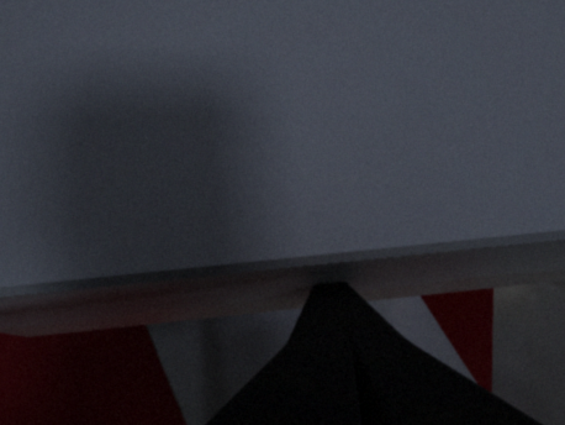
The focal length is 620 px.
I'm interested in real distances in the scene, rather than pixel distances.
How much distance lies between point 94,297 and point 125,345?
0.255 meters

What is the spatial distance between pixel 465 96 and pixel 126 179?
0.052 meters

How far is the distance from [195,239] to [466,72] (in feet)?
0.159

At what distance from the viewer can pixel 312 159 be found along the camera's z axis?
0.296 feet

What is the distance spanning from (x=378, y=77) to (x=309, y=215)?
0.025 meters

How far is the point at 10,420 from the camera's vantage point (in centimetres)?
32.1

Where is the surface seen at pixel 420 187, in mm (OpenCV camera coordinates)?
(20, -4, 89)

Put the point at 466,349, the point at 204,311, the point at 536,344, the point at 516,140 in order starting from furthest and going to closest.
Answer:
the point at 536,344 → the point at 466,349 → the point at 204,311 → the point at 516,140

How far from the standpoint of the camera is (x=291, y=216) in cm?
8.8

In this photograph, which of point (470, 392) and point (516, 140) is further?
point (516, 140)

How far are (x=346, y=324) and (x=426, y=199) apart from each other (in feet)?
0.071

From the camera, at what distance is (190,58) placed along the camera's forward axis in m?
0.095

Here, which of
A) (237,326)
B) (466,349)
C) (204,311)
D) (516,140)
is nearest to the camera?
(516,140)

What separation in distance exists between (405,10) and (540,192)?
0.035 m

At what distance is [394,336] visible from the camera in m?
0.077

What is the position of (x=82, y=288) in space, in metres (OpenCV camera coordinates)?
(-0.028, 0.010, 0.086)

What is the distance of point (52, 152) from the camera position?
90 millimetres

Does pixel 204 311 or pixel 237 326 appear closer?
pixel 204 311

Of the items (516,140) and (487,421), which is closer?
(487,421)

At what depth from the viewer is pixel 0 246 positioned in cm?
8.6

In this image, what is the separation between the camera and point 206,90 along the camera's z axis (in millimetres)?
94

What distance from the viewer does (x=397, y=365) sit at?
2.69 inches

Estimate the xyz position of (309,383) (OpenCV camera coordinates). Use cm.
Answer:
(0.3, 1.7, 6.3)
